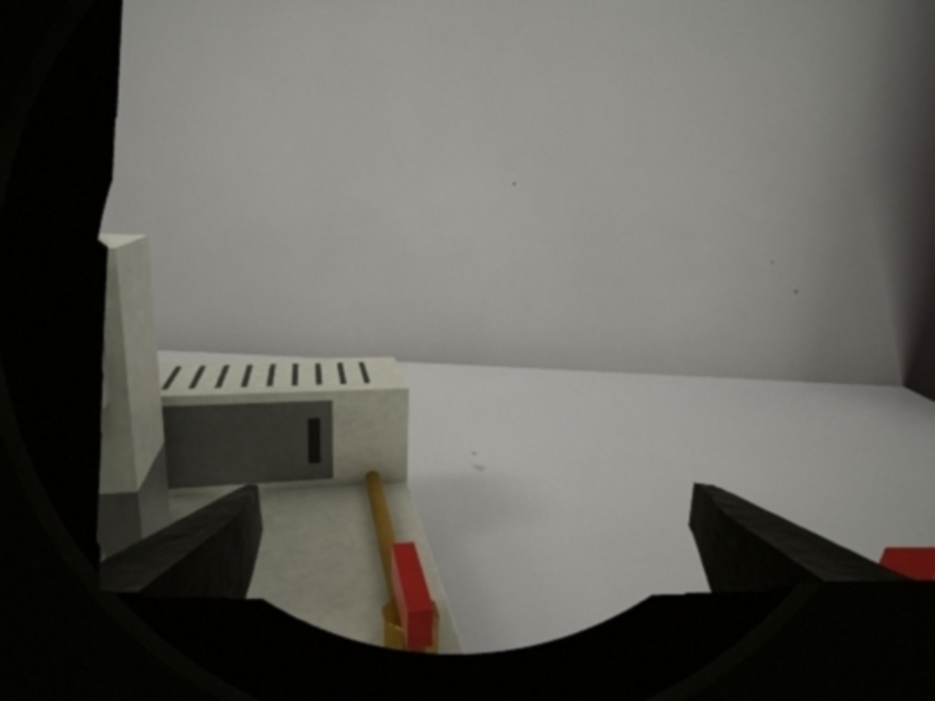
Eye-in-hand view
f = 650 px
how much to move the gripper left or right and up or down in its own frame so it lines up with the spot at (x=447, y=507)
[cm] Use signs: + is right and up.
[-1.2, -15.1]

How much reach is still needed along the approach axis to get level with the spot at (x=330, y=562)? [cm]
11.4

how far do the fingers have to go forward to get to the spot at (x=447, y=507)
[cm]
24.8

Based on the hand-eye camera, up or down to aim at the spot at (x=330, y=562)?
down

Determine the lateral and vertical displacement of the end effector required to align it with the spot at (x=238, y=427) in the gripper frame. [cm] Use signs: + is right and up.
[-11.0, -6.1]

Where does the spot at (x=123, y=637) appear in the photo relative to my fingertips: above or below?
below

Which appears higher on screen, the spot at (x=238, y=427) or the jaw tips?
the spot at (x=238, y=427)

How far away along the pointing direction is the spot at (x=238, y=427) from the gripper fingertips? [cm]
17.4

